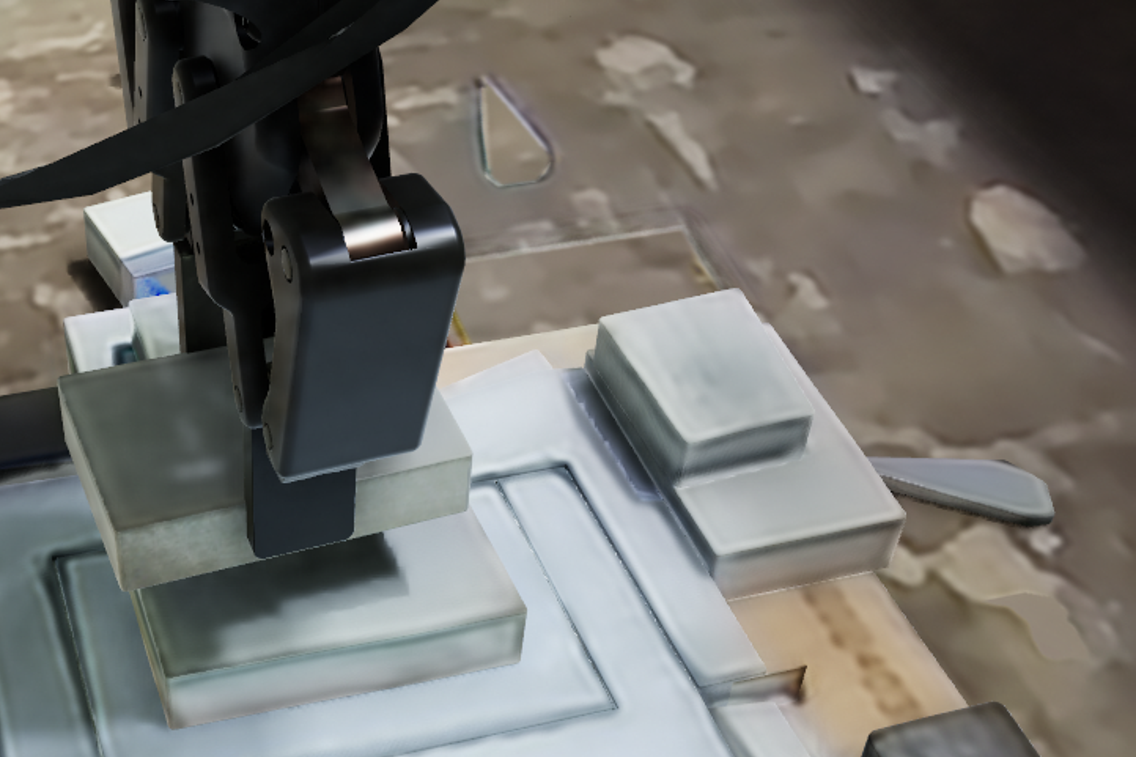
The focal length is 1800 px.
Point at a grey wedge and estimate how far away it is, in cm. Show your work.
Position in the image: (999, 482)
Edge pixels: (872, 456), (1052, 502)
Size in the image = sqrt((1052 - 872)^2 + (502 - 456)^2) = 186 px
Physical size: about 4.9 cm
Depth = focal length * physical size / size in the image = 1800 * 4.9 / 186 = 47.4 cm
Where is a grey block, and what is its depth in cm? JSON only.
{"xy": [189, 428], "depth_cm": 37.8}
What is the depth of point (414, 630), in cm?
39.5
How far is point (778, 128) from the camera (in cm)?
63.7
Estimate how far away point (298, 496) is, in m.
0.359
